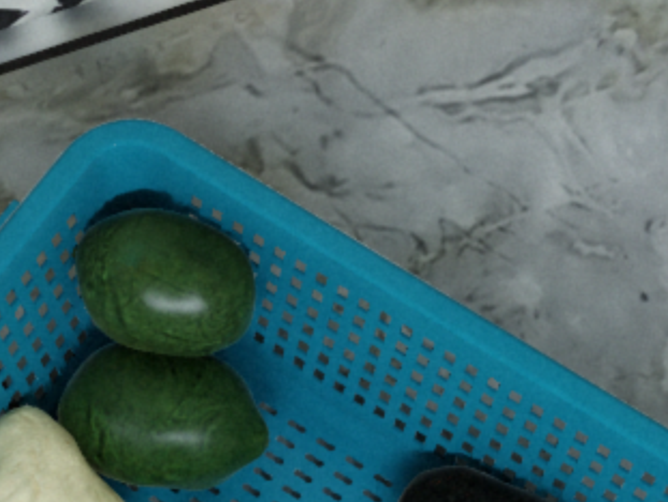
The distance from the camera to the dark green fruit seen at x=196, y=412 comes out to 97 centimetres.
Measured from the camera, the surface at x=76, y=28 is 113 centimetres away.
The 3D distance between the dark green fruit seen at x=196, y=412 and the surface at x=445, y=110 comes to 22 centimetres.
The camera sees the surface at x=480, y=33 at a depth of 112 centimetres.
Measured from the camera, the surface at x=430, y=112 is 110 centimetres away.
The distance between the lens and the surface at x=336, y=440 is 103 centimetres.
